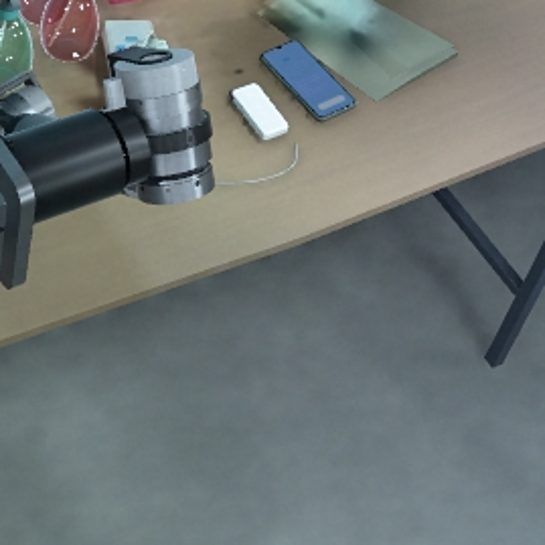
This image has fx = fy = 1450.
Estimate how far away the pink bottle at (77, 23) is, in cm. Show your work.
Actual size ≈ 8.6 cm
Edges: (41, 23), (98, 23)
Apparent size = 98 - 41 = 57 px
Depth = focal length * actual size / apparent size = 1450 * 8.6 / 57 = 218.8 cm
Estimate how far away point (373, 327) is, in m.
2.97
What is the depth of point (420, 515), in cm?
268.0
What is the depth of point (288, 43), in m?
2.32
